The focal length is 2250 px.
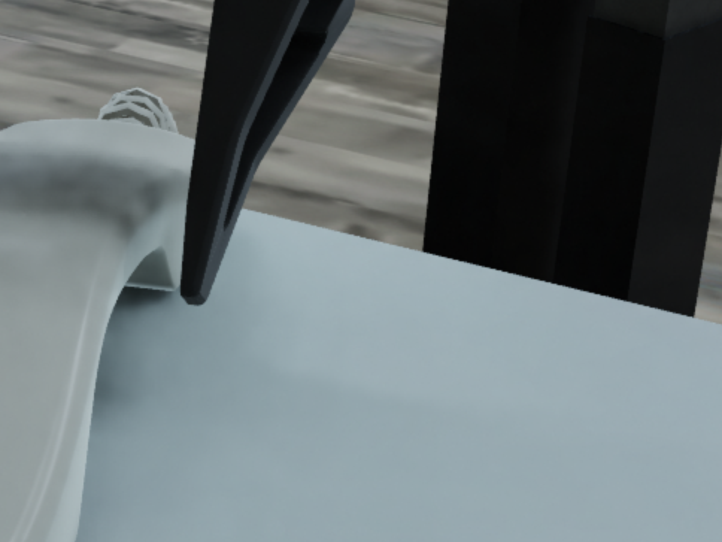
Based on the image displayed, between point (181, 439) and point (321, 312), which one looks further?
point (321, 312)

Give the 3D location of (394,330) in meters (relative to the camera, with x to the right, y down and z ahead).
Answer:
(0.007, 0.013, 0.478)

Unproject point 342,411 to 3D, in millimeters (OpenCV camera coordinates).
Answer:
(-4, 28, 444)

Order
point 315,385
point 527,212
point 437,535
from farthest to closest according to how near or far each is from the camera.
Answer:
1. point 527,212
2. point 315,385
3. point 437,535

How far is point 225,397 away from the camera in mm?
445

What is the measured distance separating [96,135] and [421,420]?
11.4 centimetres

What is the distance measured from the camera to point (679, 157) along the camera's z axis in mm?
1248

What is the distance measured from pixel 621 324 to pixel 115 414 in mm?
119

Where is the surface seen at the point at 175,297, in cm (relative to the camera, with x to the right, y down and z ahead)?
(-4.0, 0.6, 48.4)

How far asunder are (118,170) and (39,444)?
110mm

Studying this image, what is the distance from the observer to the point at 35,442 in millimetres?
361

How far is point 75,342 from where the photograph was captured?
0.383m

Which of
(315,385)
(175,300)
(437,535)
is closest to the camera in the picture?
(437,535)

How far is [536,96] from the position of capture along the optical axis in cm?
129.1

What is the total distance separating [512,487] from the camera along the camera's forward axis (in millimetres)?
422

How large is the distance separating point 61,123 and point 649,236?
2.521ft

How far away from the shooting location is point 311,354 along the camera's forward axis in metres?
0.465

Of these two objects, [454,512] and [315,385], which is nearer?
[454,512]

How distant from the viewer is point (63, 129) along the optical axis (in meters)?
0.513

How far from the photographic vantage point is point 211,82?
0.416 metres

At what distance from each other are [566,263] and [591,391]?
82.0cm

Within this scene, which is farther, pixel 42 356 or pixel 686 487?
pixel 686 487
